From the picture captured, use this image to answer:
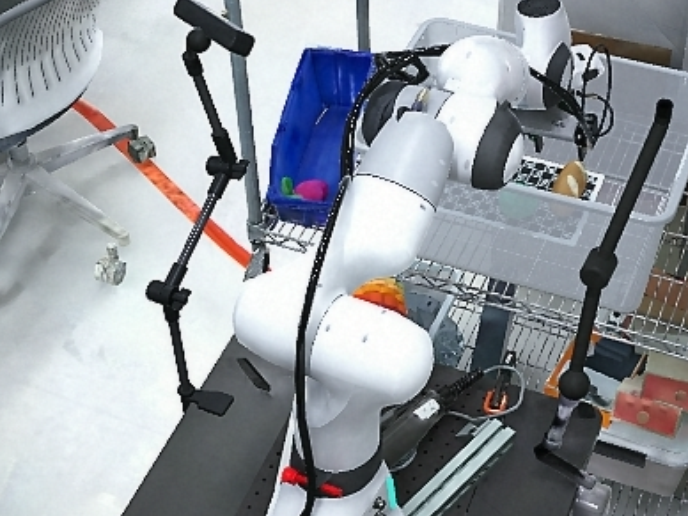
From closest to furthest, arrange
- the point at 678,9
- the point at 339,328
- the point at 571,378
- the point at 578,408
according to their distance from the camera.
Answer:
the point at 339,328
the point at 571,378
the point at 578,408
the point at 678,9

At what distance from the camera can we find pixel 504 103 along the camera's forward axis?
1.767m

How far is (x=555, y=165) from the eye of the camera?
2516 millimetres

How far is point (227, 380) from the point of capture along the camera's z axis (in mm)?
2145

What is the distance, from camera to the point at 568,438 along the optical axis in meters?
2.032

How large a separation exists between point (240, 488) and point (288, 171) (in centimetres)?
68.8

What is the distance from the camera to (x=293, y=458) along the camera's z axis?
1.781 m

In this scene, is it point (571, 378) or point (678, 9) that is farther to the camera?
point (678, 9)

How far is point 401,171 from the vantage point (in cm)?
164.5

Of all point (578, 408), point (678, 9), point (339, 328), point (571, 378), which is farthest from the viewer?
point (678, 9)

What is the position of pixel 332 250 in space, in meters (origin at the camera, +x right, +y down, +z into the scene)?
(-0.013, -0.008, 1.632)

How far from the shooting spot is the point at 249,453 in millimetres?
2042

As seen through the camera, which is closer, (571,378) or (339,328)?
(339,328)

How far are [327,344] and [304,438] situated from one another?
0.505 feet

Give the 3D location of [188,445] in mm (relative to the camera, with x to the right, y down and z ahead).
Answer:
(-230, 280, 2056)

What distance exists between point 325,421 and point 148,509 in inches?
16.77

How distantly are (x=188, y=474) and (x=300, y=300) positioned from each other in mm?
509

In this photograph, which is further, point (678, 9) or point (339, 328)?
point (678, 9)

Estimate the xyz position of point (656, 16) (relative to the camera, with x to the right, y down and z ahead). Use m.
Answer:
(0.728, -0.562, 3.154)

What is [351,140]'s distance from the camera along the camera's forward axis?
1.722 meters

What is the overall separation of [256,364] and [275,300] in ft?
1.808

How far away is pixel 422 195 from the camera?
1.650m

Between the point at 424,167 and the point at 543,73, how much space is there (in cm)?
50.4
